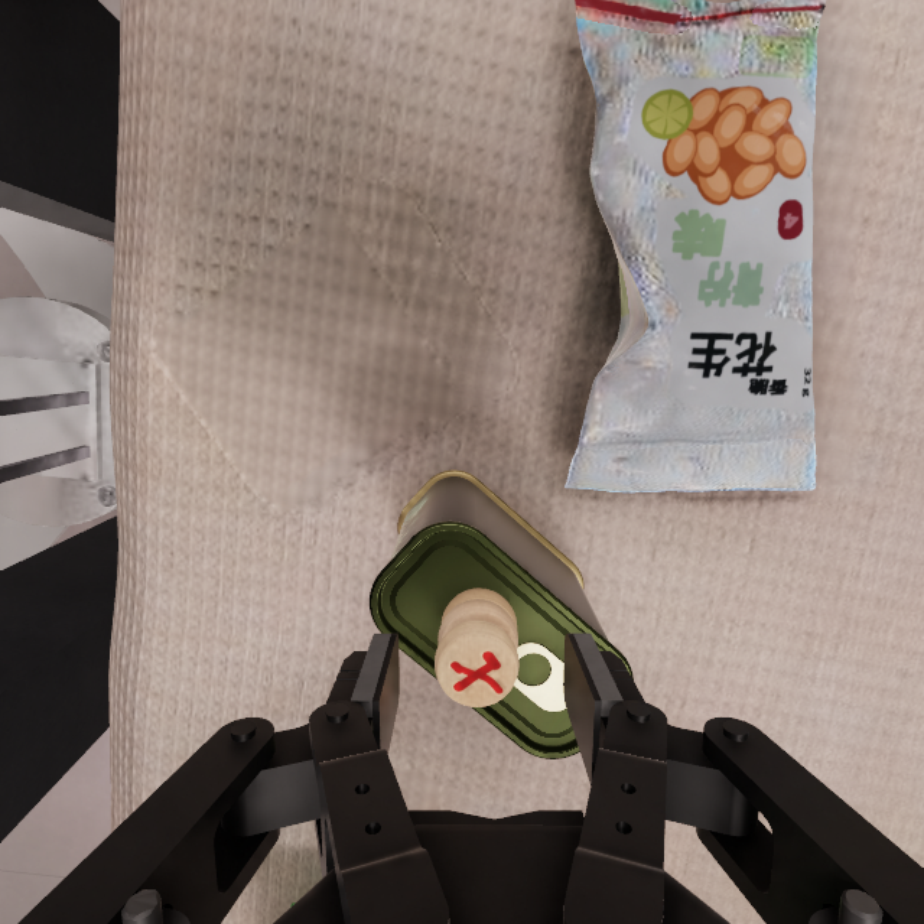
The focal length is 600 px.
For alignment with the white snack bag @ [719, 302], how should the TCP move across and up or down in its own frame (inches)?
3.7 inches to the right, then 4.3 inches up
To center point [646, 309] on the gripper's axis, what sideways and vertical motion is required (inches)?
2.4 inches to the right, then 4.1 inches up
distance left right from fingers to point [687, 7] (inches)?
3.0 inches to the right
